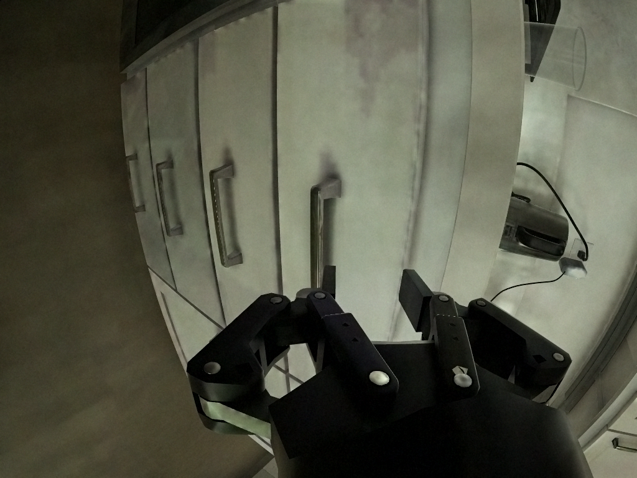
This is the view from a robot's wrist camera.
**Estimate the camera's range to pixel column 285, row 261. I need it in cm.**
35.7 cm

**Estimate the camera's range to the clear cup seen at column 563, row 51. I need it in cm.**
14.9 cm

**Estimate the camera's range to the drawer seen at column 142, row 197. I need it in cm.**
62.3 cm

**Estimate the camera's range to pixel column 35, row 363. I need it in cm.**
54.7 cm

**Estimate the camera's range to pixel column 260, row 307. I need it in cm.**
11.2 cm

**Estimate the camera's range to pixel column 193, row 444. I need it in cm.**
123.0 cm

**what is distance between pixel column 397, row 172 and pixel column 193, row 444
I need it in cm.**
174.7 cm

**Pixel column 474, row 135 or pixel column 397, row 172: which one is farther away from the camera?**
pixel column 397, row 172

